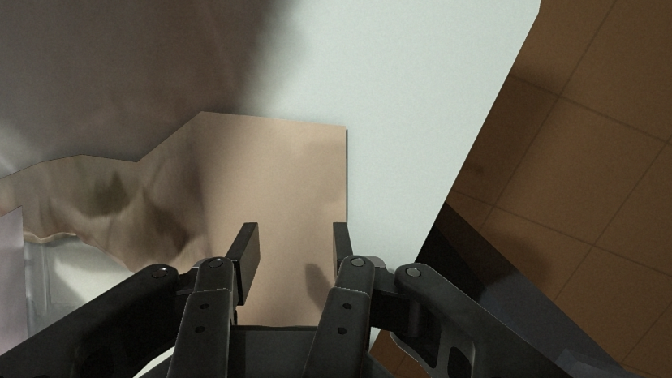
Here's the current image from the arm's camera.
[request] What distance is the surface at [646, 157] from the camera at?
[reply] Roughly 100 cm.
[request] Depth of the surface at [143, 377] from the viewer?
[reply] The depth is 7 cm.
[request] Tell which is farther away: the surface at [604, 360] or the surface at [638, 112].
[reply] I'd go with the surface at [638, 112].
